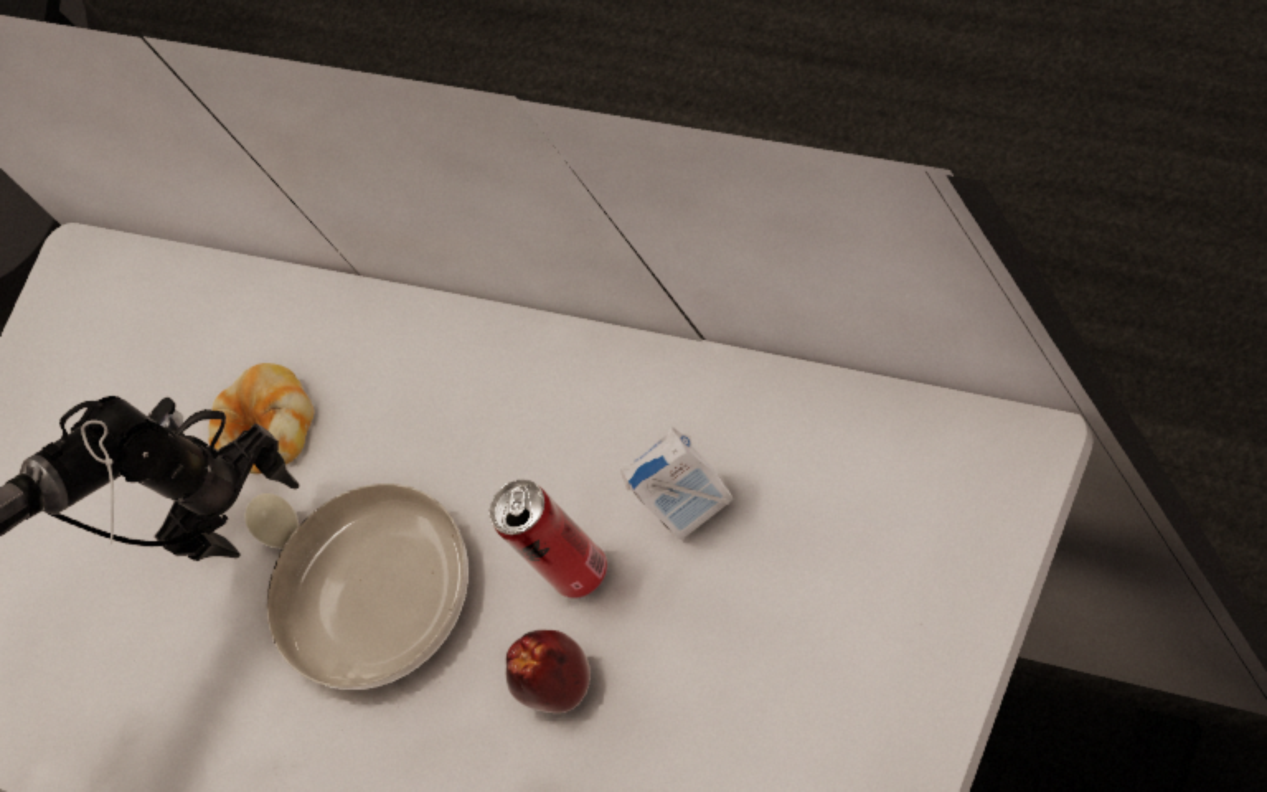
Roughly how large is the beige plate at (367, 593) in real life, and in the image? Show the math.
Real size: about 20.6 cm
Edges: (290, 664), (445, 510)
Size in pixels = sqrt((445 - 290)^2 + (664 - 510)^2) = 218 px
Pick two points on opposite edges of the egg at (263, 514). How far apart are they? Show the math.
Real size: about 5.2 cm
Edges: (248, 503), (291, 534)
Size in pixels = sqrt((291 - 248)^2 + (534 - 503)^2) = 53 px
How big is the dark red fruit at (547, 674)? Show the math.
Real size: about 7.5 cm
Edges: (547, 630), (547, 712)
Size in pixels = 712 - 630 = 82 px
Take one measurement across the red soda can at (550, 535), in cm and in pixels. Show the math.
Real size: about 5.7 cm
Edges: (526, 561), (570, 516)
Size in pixels = sqrt((570 - 526)^2 + (561 - 516)^2) = 63 px
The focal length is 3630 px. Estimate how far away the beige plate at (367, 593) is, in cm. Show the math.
Depth = focal length * real size / size in pixels = 3630 * 20.6 / 218 = 343.0 cm
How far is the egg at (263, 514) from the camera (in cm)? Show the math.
Depth = focal length * real size / size in pixels = 3630 * 5.2 / 53 = 356.2 cm
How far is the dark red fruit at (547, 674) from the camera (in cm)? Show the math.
Depth = focal length * real size / size in pixels = 3630 * 7.5 / 82 = 332.0 cm
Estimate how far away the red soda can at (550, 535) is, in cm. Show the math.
Depth = focal length * real size / size in pixels = 3630 * 5.7 / 63 = 328.4 cm
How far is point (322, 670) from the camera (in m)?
3.42
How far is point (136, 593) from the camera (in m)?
3.55
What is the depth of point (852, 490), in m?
3.28
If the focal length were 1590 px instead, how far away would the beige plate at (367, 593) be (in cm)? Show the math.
Depth = focal length * real size / size in pixels = 1590 * 20.6 / 218 = 150.2 cm
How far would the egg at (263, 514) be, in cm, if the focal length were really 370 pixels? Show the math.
Depth = focal length * real size / size in pixels = 370 * 5.2 / 53 = 36.3 cm
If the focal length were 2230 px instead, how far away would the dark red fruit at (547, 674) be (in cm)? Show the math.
Depth = focal length * real size / size in pixels = 2230 * 7.5 / 82 = 204.0 cm
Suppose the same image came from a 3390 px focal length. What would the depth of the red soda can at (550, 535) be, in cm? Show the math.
Depth = focal length * real size / size in pixels = 3390 * 5.7 / 63 = 306.7 cm
